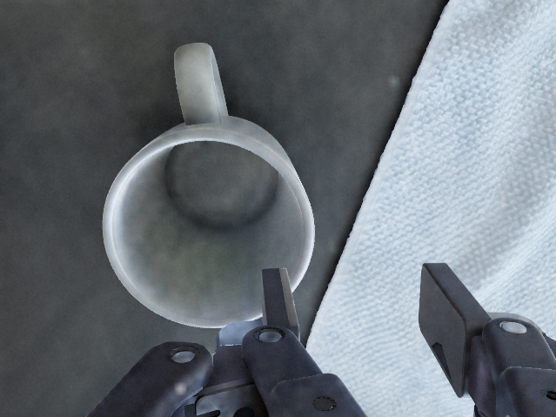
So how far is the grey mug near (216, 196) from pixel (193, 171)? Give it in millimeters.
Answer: approximately 20 millimeters
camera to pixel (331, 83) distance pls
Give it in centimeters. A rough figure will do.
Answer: approximately 33 centimeters
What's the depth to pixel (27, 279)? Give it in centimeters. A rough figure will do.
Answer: approximately 36 centimeters
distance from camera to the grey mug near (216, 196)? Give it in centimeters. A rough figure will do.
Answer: approximately 34 centimeters
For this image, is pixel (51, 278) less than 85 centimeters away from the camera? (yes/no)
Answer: yes
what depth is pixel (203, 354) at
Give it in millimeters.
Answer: approximately 114 millimeters
